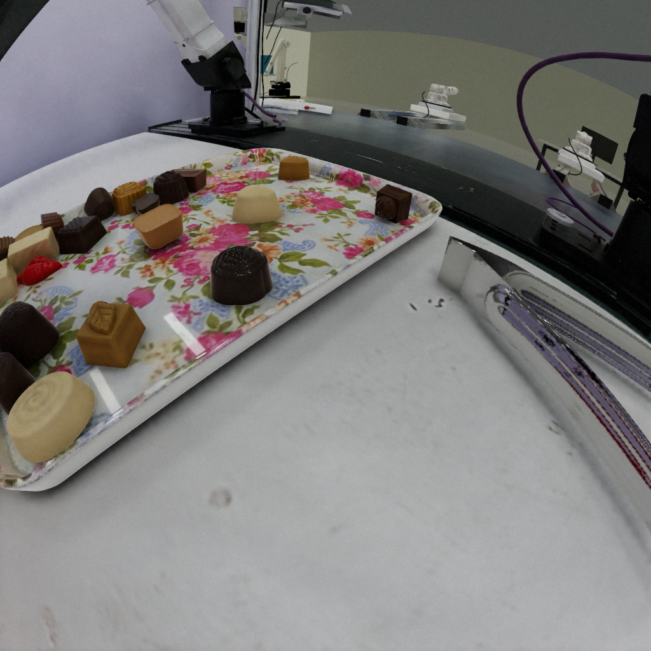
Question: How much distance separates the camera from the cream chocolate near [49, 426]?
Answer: Roughly 7.1 centimetres

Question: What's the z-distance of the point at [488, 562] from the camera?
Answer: Roughly 6.8 centimetres

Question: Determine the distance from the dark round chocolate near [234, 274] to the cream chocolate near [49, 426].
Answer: Roughly 9.1 centimetres

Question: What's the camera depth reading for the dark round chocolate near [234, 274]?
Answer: Roughly 12.5 centimetres

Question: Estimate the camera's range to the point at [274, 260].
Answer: Roughly 16.1 centimetres

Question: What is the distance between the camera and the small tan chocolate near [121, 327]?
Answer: Roughly 10.1 centimetres

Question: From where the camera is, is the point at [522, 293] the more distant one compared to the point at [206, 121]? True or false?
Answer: False

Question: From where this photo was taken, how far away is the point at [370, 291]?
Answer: Roughly 15.6 centimetres

